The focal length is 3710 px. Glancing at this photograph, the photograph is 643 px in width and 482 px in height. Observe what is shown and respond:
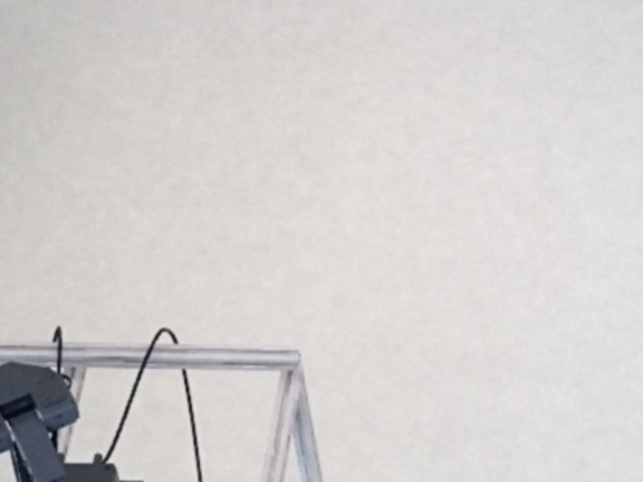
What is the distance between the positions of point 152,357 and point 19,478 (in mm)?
463

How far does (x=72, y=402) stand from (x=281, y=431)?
0.537 meters

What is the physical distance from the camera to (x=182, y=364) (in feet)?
13.204

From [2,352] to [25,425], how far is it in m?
0.607

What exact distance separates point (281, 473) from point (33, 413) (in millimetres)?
513

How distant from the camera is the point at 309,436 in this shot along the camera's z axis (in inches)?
160.76

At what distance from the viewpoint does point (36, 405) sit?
3.459m

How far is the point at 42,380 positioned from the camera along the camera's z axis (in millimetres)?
3469

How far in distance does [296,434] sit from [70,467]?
338 mm

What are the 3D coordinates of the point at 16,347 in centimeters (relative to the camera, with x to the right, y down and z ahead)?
(-33.3, 11.7, 406.0)

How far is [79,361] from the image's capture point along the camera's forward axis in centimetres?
404.8

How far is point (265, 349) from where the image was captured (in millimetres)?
4008

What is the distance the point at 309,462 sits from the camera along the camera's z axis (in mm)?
4126

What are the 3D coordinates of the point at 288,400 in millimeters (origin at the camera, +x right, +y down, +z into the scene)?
(-35, 171, 3979)

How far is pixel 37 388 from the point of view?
3464mm

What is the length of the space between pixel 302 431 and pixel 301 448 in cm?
2.3

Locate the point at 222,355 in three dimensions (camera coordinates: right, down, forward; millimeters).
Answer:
(-107, 124, 4009)

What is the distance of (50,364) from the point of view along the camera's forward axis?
405.2 centimetres
